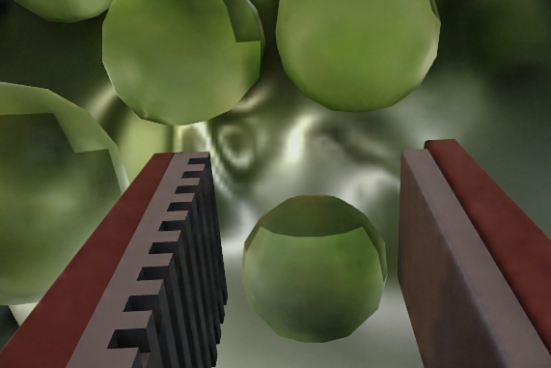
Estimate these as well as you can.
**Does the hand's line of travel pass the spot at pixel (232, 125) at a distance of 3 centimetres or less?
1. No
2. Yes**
2

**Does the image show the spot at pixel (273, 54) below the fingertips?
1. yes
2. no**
2

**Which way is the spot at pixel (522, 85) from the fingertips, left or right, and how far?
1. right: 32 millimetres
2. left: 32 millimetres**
1

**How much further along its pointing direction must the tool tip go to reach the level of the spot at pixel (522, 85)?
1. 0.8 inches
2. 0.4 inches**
1

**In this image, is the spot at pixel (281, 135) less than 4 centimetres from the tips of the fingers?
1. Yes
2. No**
1

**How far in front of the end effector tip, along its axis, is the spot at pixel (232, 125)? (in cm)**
2.0 centimetres

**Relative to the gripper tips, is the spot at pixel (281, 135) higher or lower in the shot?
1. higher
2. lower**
1

